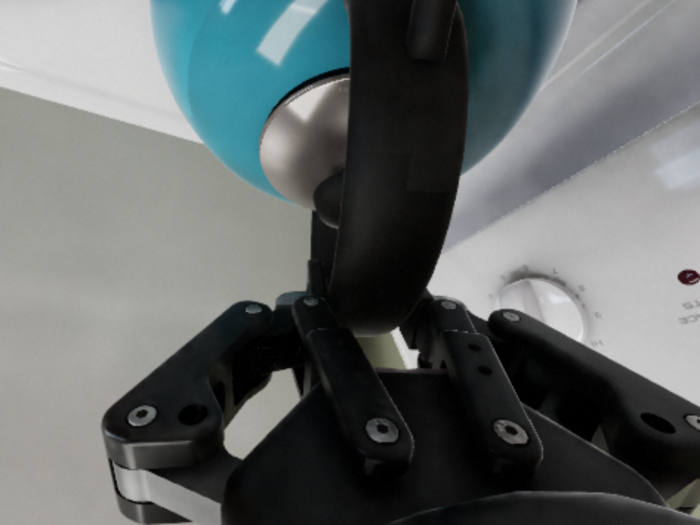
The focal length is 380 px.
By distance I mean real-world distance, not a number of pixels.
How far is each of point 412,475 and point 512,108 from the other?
6.55 inches

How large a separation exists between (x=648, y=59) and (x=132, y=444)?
33.1 centimetres

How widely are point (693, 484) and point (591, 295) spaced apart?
14.8 centimetres

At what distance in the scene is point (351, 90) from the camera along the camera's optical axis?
0.335ft

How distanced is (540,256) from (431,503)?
0.666 feet

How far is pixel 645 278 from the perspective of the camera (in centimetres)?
20.5

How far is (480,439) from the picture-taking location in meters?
0.07

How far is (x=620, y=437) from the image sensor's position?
0.09m

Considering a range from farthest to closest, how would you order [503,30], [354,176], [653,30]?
[653,30]
[503,30]
[354,176]

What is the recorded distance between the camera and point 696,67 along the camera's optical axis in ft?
0.78

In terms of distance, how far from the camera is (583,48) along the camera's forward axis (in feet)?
0.92

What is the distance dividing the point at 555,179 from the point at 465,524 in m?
0.30

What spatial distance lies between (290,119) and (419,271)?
0.279ft

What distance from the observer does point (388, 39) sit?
10.1 centimetres

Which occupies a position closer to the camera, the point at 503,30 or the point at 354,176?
the point at 354,176

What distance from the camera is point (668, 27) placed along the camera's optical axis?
0.825ft

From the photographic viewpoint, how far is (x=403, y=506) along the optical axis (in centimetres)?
6.5

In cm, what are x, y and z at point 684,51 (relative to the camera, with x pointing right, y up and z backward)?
(18.7, 12.0, -24.4)

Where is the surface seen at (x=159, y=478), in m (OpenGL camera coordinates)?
(-0.037, -0.042, -0.068)

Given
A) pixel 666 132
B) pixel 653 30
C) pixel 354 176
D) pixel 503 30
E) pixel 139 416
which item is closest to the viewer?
pixel 139 416

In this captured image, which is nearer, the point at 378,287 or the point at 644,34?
the point at 378,287

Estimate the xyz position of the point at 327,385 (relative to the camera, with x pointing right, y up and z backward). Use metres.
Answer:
(-0.006, -0.027, -0.083)

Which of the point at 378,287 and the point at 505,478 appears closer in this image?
the point at 505,478
